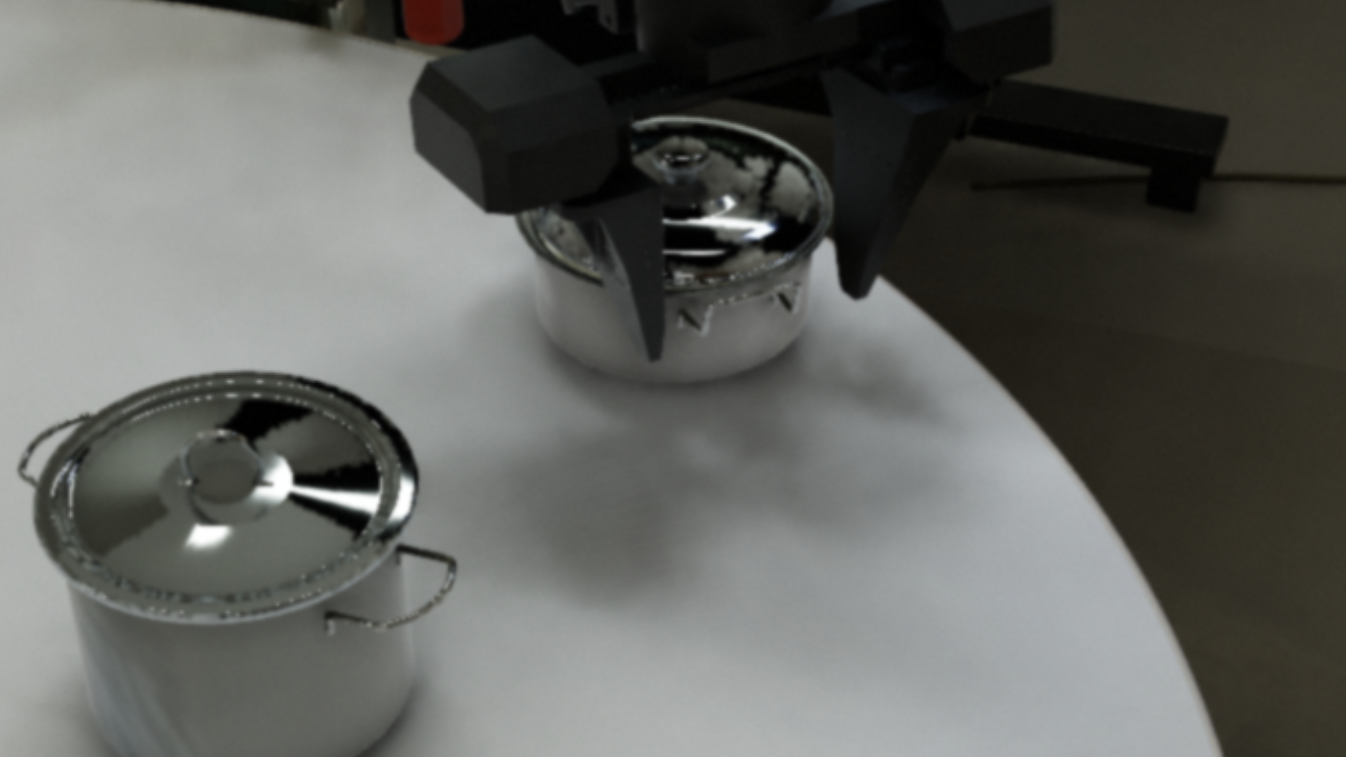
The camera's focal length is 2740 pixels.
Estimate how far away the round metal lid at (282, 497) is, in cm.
71.5
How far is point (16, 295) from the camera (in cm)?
90.0
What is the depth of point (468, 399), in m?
0.85
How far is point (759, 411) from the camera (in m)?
0.84
